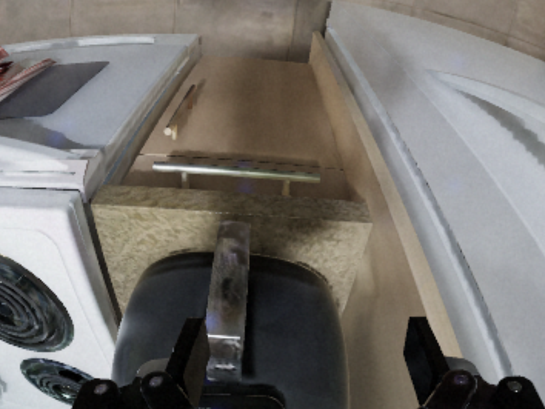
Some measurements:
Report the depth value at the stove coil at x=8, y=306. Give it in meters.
Approximately 0.434 meters.
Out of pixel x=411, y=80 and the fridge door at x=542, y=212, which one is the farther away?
I'd go with pixel x=411, y=80.
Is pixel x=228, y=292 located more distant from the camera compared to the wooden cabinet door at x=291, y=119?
no
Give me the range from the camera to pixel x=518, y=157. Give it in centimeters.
Roughly 26.7 centimeters.
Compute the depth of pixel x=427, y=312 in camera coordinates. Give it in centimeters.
I'd say 25.9 centimeters.
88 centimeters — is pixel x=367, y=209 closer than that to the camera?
yes
